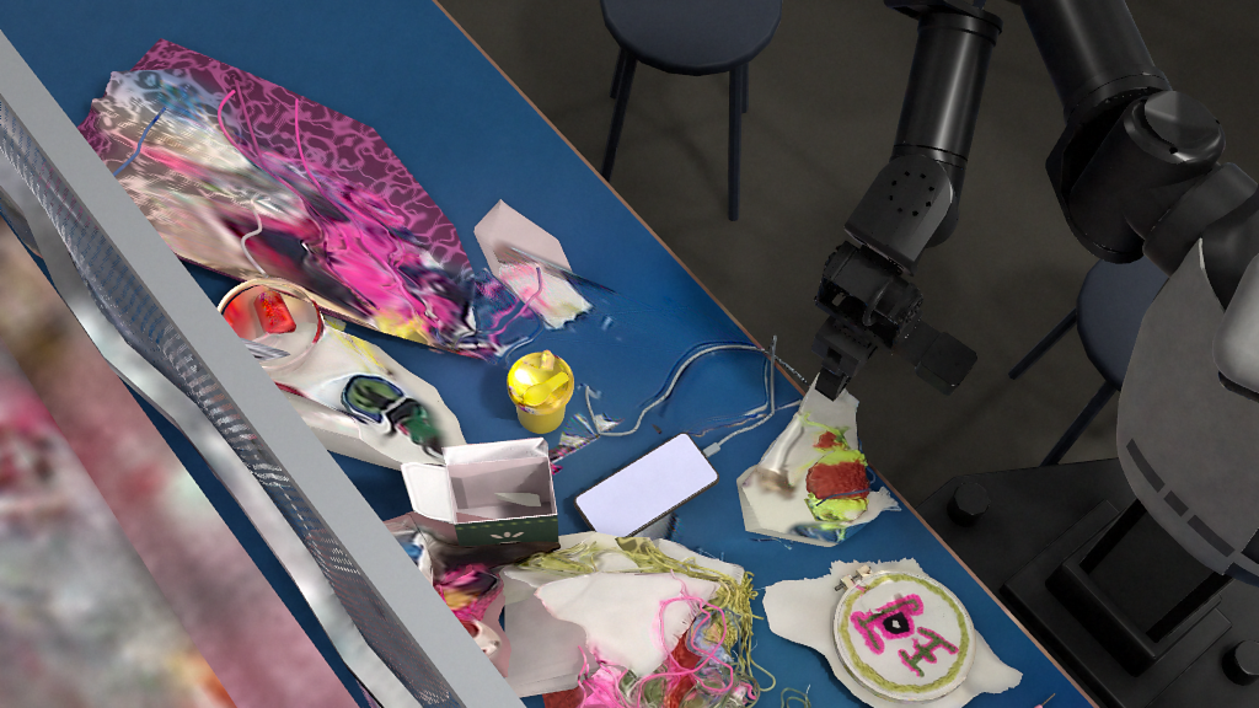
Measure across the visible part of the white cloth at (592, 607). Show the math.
Real size ≈ 23.6 cm
Opposite edges: (505, 622), (720, 586)
Size in pixels = √((720 - 505)² + (622 - 586)²) = 218 px
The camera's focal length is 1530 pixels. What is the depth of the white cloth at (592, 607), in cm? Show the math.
Depth = focal length · real size / size in pixels = 1530 · 23.6 / 218 = 165.6 cm
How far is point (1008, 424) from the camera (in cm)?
264.0
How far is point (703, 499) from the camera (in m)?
1.751
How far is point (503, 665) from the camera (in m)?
1.593
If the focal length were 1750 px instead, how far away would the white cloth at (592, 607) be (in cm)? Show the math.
Depth = focal length · real size / size in pixels = 1750 · 23.6 / 218 = 189.4 cm
